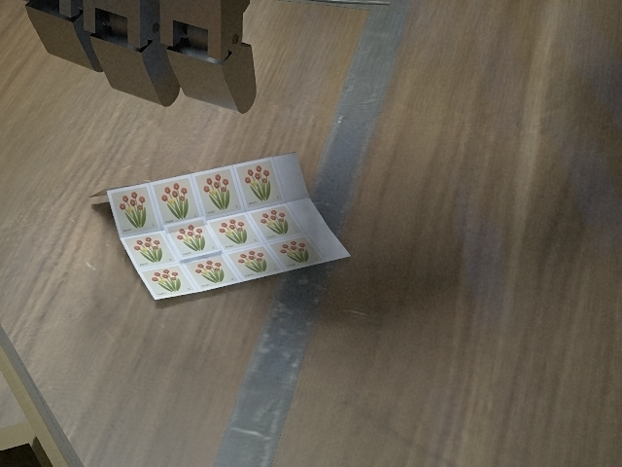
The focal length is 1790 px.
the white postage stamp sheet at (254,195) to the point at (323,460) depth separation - 15 cm
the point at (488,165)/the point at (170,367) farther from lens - the point at (488,165)
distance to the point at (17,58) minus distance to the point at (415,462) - 30 cm
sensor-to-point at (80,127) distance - 98 cm
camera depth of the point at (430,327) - 83 cm
